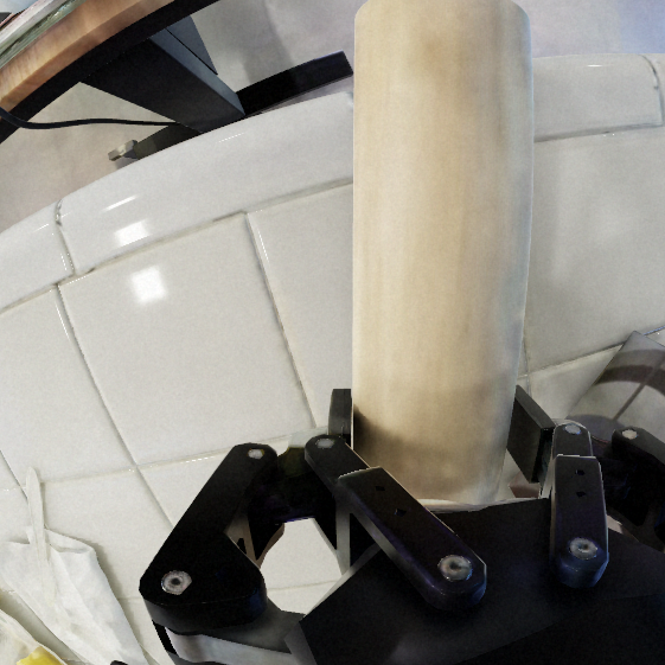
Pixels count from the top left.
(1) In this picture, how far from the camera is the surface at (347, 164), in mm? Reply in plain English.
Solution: The distance from the camera to the surface at (347, 164) is 181 millimetres.
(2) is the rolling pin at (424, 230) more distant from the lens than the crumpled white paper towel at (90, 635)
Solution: no
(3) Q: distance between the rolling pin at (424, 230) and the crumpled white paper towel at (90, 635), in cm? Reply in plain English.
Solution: The vector from the rolling pin at (424, 230) to the crumpled white paper towel at (90, 635) has a length of 40.6 centimetres.
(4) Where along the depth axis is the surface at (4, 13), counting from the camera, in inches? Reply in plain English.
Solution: Looking through the camera, the surface at (4, 13) is about 10.3 inches away.
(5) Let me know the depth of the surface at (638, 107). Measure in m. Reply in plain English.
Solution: In this image, the depth of the surface at (638, 107) is roughly 0.162 metres.
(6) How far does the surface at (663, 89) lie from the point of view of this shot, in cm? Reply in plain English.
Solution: The estimated depth of the surface at (663, 89) from the camera is 15.7 centimetres.
